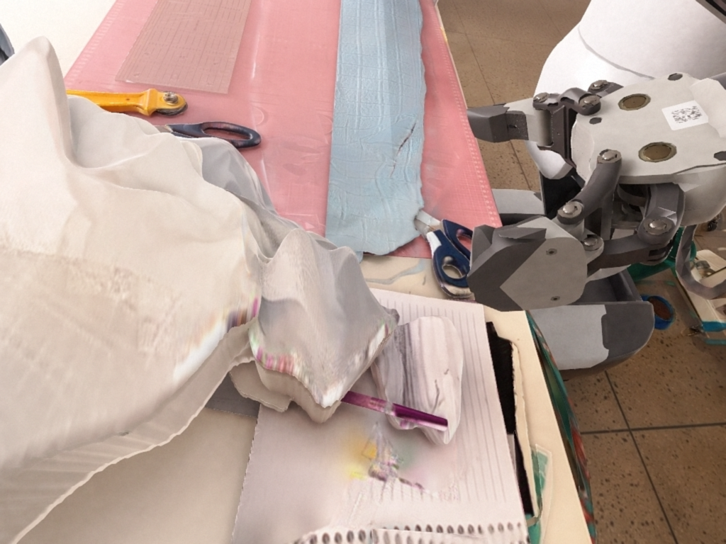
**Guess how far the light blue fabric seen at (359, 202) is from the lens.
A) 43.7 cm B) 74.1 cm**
A

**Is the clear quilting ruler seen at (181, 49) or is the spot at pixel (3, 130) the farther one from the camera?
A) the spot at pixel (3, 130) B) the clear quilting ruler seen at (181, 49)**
B

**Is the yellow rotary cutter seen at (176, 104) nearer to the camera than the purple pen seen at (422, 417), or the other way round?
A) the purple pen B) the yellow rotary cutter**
A

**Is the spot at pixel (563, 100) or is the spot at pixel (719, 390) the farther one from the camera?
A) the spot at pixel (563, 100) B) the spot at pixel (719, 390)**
B

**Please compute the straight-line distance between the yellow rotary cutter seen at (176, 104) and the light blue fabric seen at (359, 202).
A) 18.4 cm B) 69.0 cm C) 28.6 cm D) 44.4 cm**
C

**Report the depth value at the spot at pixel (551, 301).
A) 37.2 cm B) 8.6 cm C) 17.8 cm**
C

